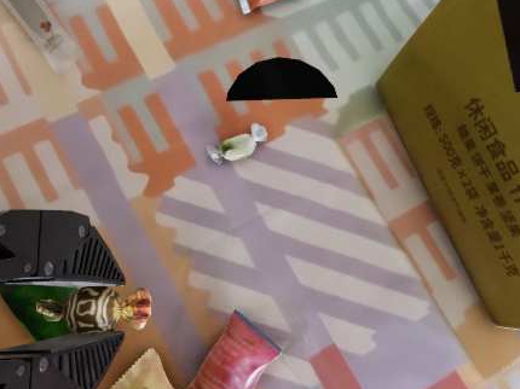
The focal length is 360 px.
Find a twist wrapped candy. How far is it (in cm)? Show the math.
Position in the image: (238, 145)
Edge pixels: (212, 159), (265, 131)
Size in the image = sqrt((265 - 212)**2 + (159 - 131)**2) = 60 px
Actual size ~ 4.9 cm
Depth = focal length * actual size / size in the image = 360 * 4.9 / 60 = 29.4 cm
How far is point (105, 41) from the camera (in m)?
0.31
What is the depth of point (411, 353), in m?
0.29
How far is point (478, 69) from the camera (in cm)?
22.2
